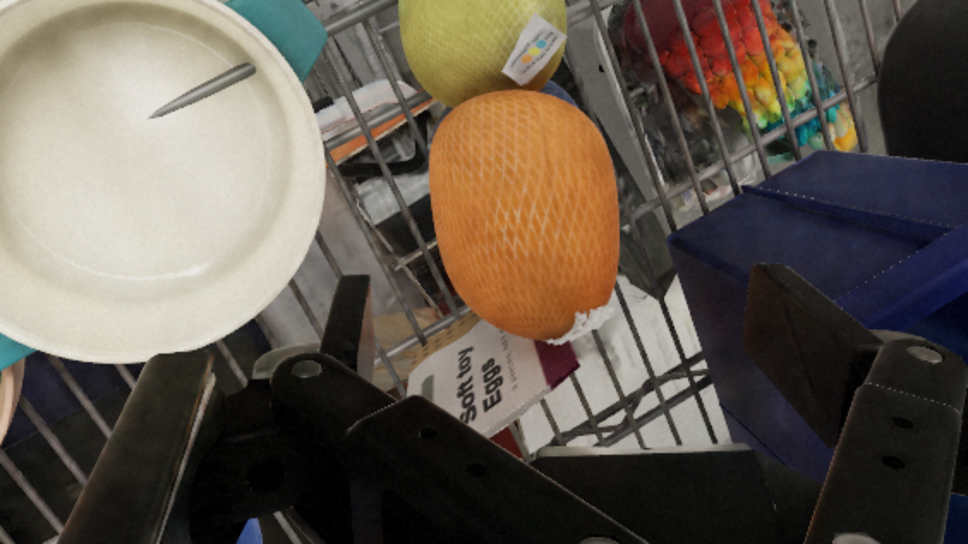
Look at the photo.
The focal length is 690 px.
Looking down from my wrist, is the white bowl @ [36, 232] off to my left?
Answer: Yes
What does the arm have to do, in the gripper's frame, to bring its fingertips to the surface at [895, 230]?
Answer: Right: 15.2 cm, down: 2.1 cm, forward: 9.4 cm
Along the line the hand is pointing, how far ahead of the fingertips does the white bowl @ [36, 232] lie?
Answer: 9.3 cm
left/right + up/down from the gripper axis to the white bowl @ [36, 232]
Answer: Left: 17.7 cm, down: 2.1 cm
